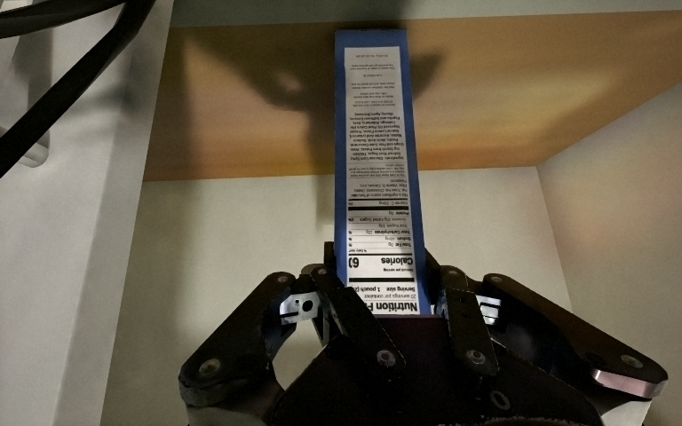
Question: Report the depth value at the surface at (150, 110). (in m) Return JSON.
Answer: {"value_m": 0.13}

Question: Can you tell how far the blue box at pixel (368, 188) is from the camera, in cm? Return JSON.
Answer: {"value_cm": 15}

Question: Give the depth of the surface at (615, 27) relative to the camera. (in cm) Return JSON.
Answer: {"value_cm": 19}

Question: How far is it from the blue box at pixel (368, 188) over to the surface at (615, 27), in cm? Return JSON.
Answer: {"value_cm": 24}

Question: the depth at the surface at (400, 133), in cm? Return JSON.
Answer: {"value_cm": 16}

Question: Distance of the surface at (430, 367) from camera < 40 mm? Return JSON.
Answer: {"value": false}

